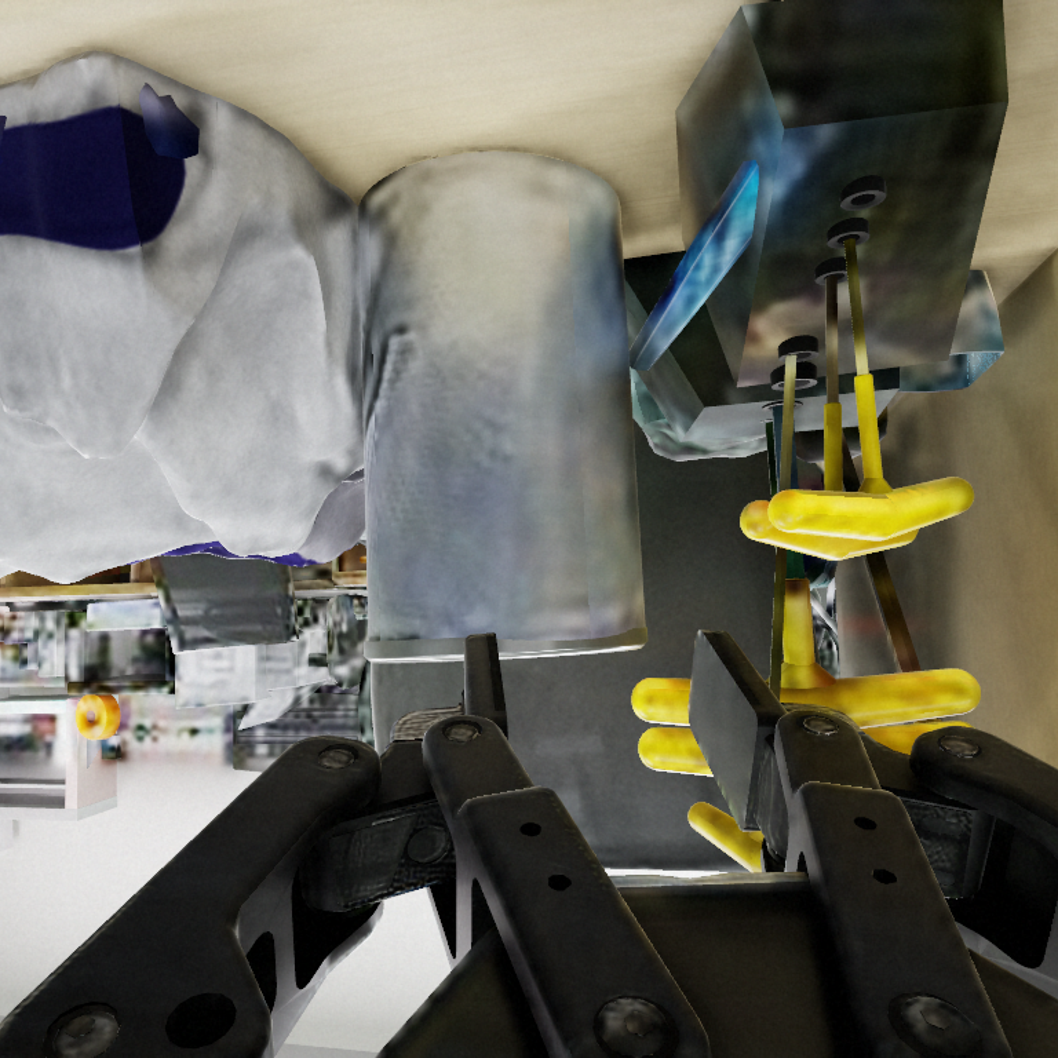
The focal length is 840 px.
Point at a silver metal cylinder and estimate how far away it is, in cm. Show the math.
Position in the image: (496, 550)
Opposite edges: (483, 150), (506, 658)
Size in pixels = √((506 - 483)² + (658 - 150)²) = 509 px
True size ≈ 15.3 cm
Depth = focal length × true size / size in pixels = 840 × 15.3 / 509 = 25.2 cm
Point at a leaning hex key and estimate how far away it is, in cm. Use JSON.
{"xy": [890, 621], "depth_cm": 38.3}
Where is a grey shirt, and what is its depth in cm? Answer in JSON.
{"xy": [138, 273], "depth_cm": 20.8}
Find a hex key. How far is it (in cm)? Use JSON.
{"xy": [834, 517], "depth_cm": 21.9}
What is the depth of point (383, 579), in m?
0.259
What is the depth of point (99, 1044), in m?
0.072
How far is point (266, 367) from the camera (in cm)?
26.9
